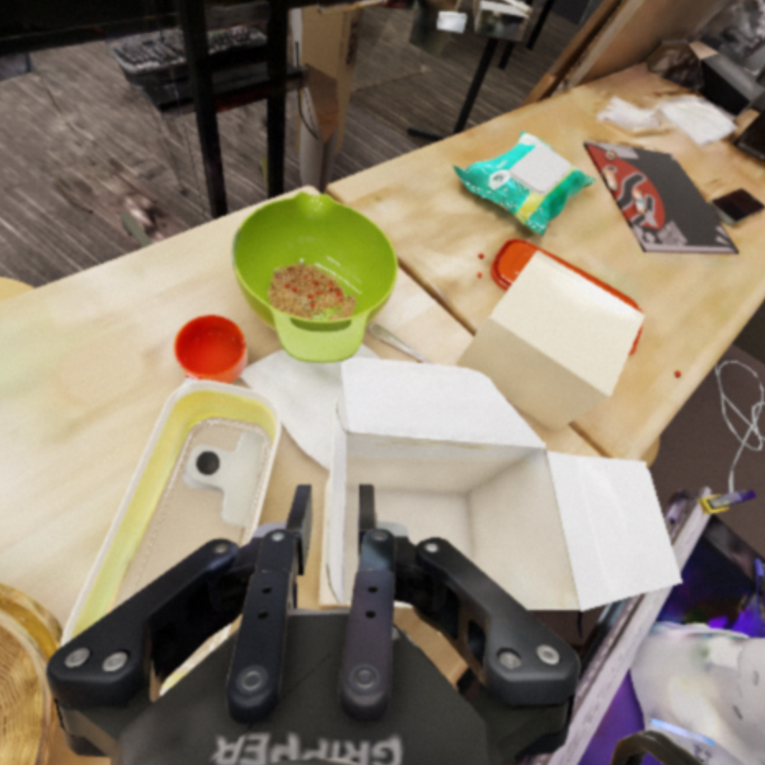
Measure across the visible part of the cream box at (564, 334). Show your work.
True size ≈ 17.2 cm
Edges: (515, 405), (597, 287)
Size in pixels = √((597 - 515)² + (405 - 287)²) = 144 px
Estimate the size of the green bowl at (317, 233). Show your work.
True size ≈ 18.6 cm
Edges: (237, 230), (377, 316)
Size in pixels = √((377 - 237)² + (316 - 230)²) = 164 px
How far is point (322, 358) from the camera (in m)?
0.417
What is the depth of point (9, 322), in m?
0.456
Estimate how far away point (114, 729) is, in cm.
9.8
